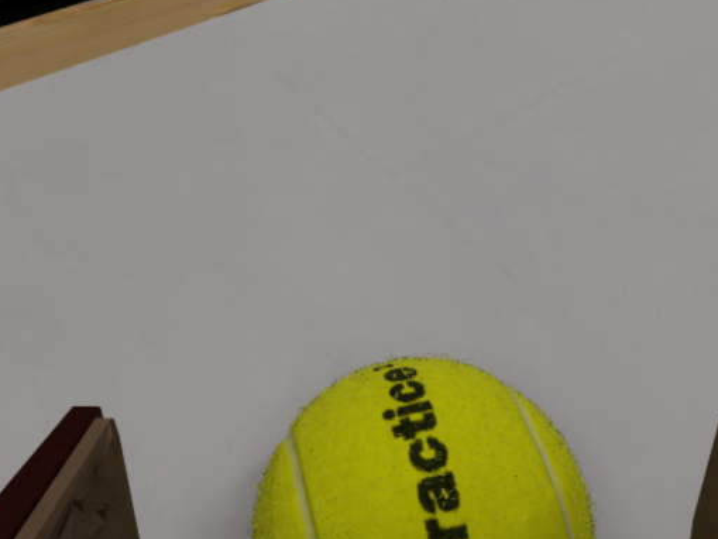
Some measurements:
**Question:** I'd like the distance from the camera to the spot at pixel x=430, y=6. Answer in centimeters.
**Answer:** 33.6 cm

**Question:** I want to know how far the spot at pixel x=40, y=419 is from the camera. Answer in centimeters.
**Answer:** 18.9 cm

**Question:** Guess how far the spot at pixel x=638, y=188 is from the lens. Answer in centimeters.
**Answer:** 24.2 cm

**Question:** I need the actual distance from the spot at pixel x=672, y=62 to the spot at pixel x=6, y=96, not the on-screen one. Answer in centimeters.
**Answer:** 30.0 cm

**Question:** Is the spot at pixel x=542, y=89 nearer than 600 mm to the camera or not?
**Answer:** yes

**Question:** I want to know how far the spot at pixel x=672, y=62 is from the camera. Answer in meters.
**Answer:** 0.295 m

